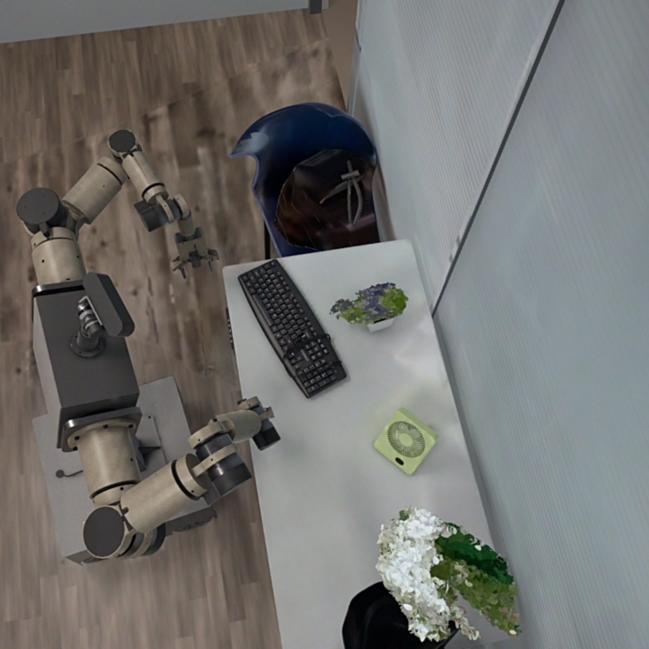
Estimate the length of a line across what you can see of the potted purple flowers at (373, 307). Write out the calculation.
Actual size ≈ 18.9 cm
Opposite edges: (345, 318), (405, 296)
Size in pixels = sqrt((405 - 345)^2 + (318 - 296)^2) = 64 px
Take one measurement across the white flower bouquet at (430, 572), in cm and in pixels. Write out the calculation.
Actual size ≈ 29.5 cm
Opposite edges: (381, 576), (507, 568)
Size in pixels = sqrt((507 - 381)^2 + (576 - 568)^2) = 126 px
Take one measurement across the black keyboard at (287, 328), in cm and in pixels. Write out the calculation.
Actual size ≈ 16.0 cm
Opposite edges: (268, 340), (314, 313)
Size in pixels = sqrt((314 - 268)^2 + (340 - 313)^2) = 53 px
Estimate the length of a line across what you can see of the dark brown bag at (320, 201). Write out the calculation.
Actual size ≈ 34.7 cm
Opposite edges: (277, 209), (365, 193)
Size in pixels = sqrt((365 - 277)^2 + (209 - 193)^2) = 89 px
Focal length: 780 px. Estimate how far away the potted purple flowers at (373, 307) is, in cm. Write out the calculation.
Depth = focal length * actual size / size in pixels = 780 * 18.9 / 64 = 230.3 cm
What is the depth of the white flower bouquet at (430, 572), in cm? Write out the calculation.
Depth = focal length * actual size / size in pixels = 780 * 29.5 / 126 = 182.6 cm
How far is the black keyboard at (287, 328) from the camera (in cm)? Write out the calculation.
Depth = focal length * actual size / size in pixels = 780 * 16.0 / 53 = 235.5 cm
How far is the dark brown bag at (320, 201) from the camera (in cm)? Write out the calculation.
Depth = focal length * actual size / size in pixels = 780 * 34.7 / 89 = 304.1 cm
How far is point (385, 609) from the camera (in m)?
1.839
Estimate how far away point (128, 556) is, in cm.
169.8
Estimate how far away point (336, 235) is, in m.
2.808
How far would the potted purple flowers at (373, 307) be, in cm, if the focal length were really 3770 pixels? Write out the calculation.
Depth = focal length * actual size / size in pixels = 3770 * 18.9 / 64 = 1113.3 cm
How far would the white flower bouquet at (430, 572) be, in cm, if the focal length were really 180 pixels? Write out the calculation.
Depth = focal length * actual size / size in pixels = 180 * 29.5 / 126 = 42.1 cm
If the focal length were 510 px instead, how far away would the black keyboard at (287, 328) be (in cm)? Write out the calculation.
Depth = focal length * actual size / size in pixels = 510 * 16.0 / 53 = 154.0 cm
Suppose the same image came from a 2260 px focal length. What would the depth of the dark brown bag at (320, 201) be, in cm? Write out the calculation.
Depth = focal length * actual size / size in pixels = 2260 * 34.7 / 89 = 881.1 cm
